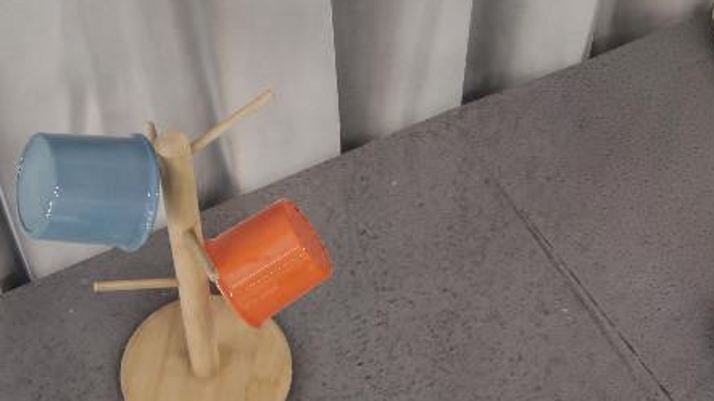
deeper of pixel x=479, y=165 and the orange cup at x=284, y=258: pixel x=479, y=165
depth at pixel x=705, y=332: 112 centimetres
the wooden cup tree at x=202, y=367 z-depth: 106 centimetres
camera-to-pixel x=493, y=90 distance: 131 centimetres
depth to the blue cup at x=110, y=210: 84 centimetres
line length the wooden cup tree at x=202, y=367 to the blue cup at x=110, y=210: 26 centimetres
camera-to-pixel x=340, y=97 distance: 121 centimetres
